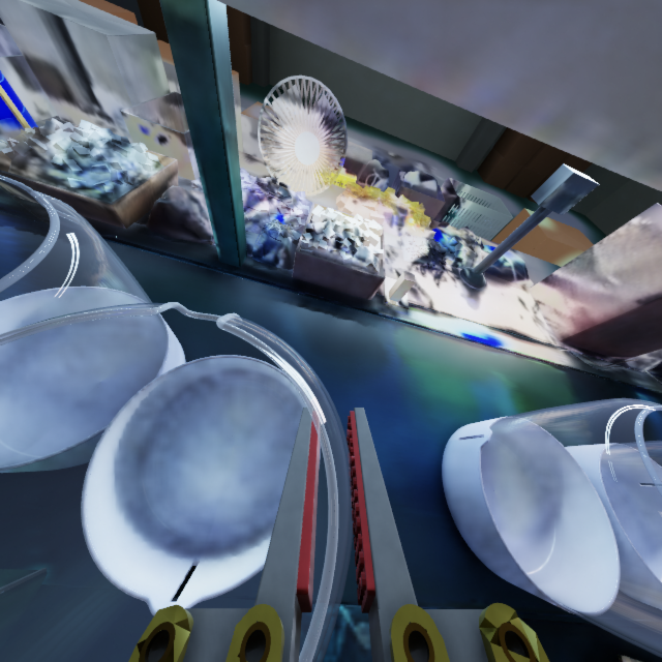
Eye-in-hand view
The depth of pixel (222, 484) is 8.7 inches.
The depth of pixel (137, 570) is 6.0 inches.
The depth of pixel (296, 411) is 10.2 inches.
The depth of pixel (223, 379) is 10.1 inches.
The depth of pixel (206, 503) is 8.4 inches.
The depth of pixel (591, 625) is 9.9 inches.
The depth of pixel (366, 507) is 2.6 inches.
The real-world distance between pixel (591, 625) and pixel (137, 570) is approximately 19.5 inches.
